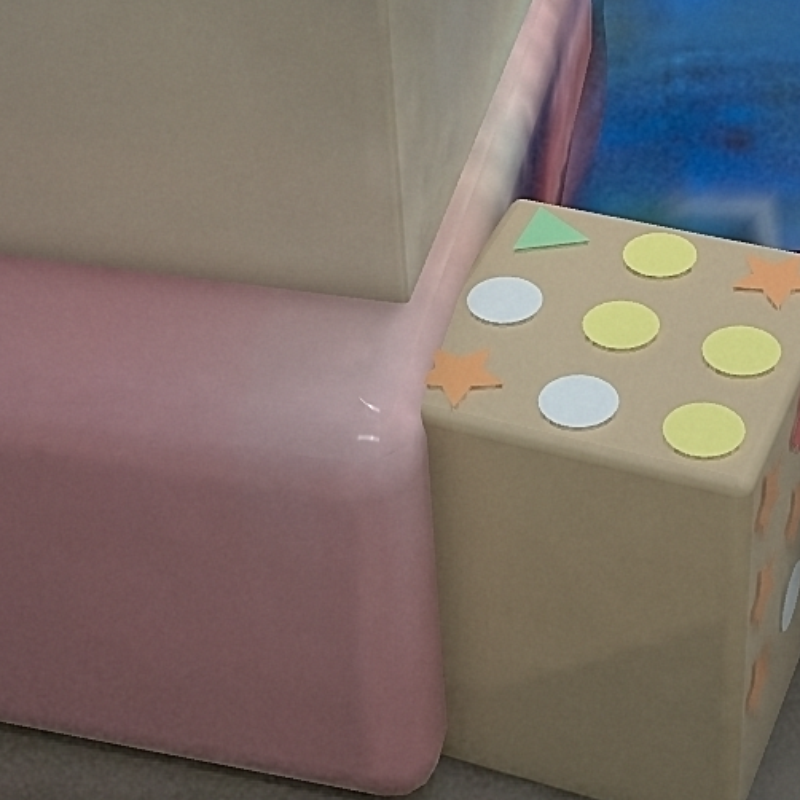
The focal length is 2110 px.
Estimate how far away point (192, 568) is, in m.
0.308
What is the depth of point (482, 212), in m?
0.334
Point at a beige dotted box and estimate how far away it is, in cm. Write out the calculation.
Position in the image: (636, 373)
Edges: (563, 790), (674, 229)
Apparent span = sqrt((674 - 563)^2 + (790 - 229)^2) = 572 px
Real span ≈ 8.9 cm
Depth = focal length * real span / apparent span = 2110 * 8.9 / 572 = 32.8 cm
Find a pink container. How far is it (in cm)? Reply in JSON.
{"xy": [109, 595], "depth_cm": 31.7}
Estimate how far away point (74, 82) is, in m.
0.300
